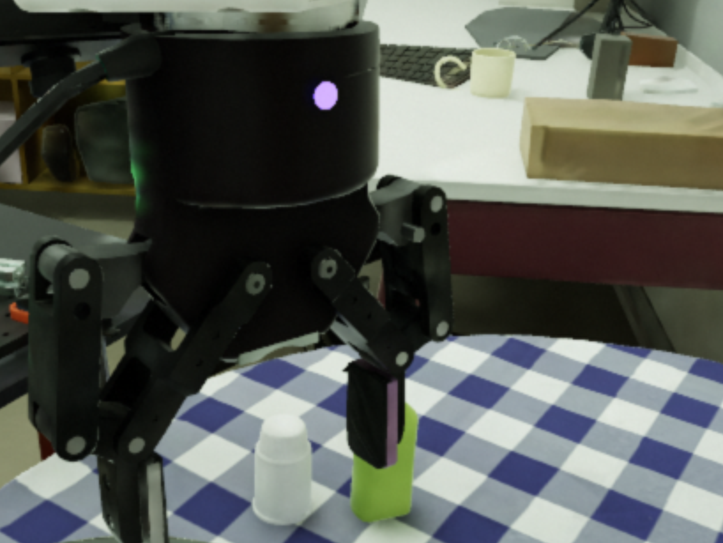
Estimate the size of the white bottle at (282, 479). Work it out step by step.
Real size ~ 7.8 cm
Endpoints: (282, 414), (282, 524)
Size in the image = 524 - 414 = 110 px
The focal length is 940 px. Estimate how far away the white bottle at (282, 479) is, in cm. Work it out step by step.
Depth = focal length * real size / size in the image = 940 * 7.8 / 110 = 66.7 cm
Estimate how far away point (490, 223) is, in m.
1.382
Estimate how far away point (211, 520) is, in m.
0.665
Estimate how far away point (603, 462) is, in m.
0.746
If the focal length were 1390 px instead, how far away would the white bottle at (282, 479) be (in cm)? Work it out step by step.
Depth = focal length * real size / size in the image = 1390 * 7.8 / 110 = 98.6 cm
